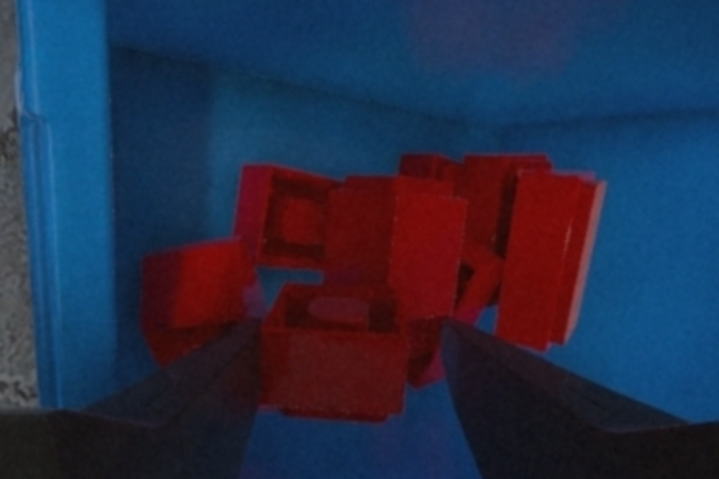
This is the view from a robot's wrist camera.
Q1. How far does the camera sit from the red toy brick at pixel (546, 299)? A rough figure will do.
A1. about 15 centimeters

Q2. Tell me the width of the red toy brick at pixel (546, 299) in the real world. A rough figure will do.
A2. about 3 centimeters

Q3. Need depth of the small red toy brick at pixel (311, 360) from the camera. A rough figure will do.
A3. about 9 centimeters

